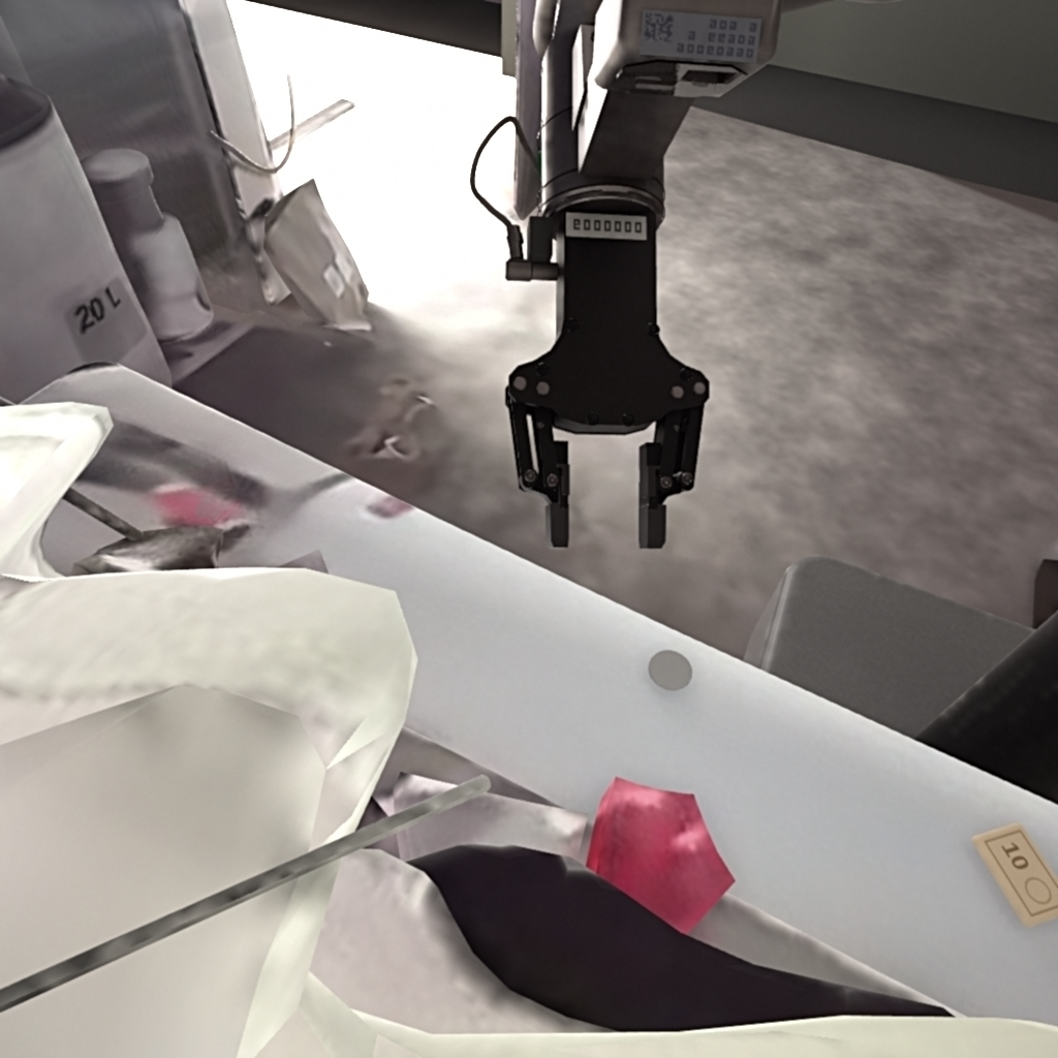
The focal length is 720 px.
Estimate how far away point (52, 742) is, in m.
0.121
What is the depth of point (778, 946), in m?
0.298
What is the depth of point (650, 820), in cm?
31.7
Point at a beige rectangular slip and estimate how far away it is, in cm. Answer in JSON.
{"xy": [1010, 857], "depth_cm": 32.1}
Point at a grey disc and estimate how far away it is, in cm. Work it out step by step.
Pixel: (672, 670)
Edges: (650, 660), (690, 680)
Span in the image = √((690 - 650)² + (680 - 660)²) = 45 px
Physical span ≈ 2.3 cm
Depth = focal length × physical span / span in the image = 720 × 2.3 / 45 = 36.8 cm
